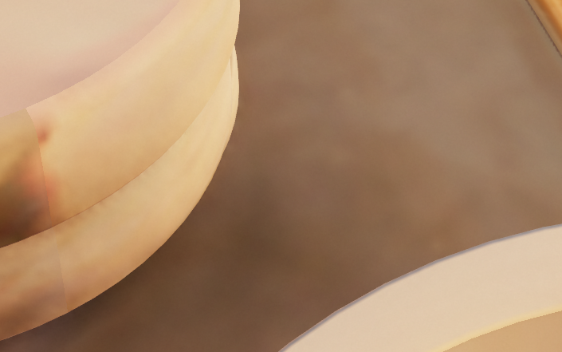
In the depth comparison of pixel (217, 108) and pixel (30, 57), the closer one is pixel (30, 57).
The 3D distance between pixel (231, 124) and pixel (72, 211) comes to 8 centimetres.
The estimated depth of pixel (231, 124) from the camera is 26 centimetres.
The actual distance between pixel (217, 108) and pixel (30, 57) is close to 5 centimetres.
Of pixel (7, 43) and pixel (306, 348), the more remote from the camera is pixel (7, 43).
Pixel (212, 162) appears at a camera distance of 22 centimetres.
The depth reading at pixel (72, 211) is 19 centimetres.
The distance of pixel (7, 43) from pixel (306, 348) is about 9 centimetres.
